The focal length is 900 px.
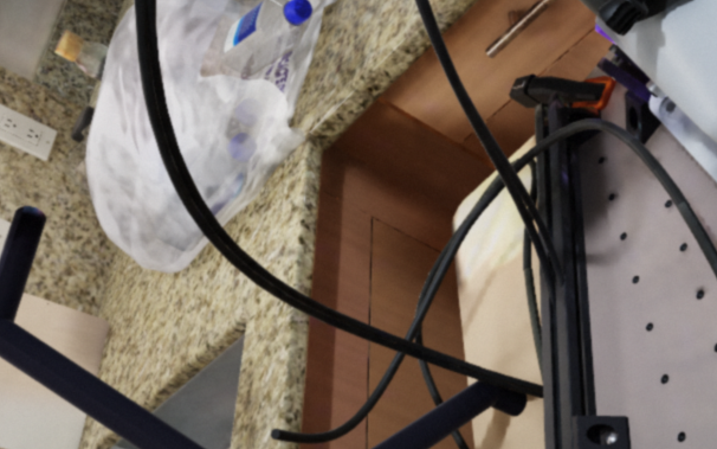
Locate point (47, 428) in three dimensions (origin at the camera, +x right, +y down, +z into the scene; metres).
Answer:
(-0.418, 0.274, 1.210)

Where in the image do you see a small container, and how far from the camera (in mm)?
[76,50], 1436 mm

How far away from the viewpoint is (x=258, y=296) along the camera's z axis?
3.026 ft

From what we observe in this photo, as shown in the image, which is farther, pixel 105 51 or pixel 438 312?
pixel 105 51

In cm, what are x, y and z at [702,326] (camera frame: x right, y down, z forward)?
(20.9, 6.2, 54.4)

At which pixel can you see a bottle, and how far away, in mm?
(251, 39), 1151 mm

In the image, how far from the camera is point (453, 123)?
1025 millimetres

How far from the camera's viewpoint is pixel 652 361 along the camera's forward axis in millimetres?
564

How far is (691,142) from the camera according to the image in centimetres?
56.8

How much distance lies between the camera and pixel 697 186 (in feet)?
1.956

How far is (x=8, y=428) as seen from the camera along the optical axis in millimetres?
1186

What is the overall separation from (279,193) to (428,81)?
0.205 meters

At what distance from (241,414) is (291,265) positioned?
5.91 inches

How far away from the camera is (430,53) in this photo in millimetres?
952

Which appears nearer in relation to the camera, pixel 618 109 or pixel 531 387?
pixel 531 387

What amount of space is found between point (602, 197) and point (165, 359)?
0.610 metres

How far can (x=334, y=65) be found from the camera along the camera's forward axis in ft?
3.352

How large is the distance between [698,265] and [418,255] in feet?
1.643

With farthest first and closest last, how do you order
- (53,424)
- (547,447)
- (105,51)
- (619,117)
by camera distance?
(105,51) > (53,424) > (619,117) > (547,447)
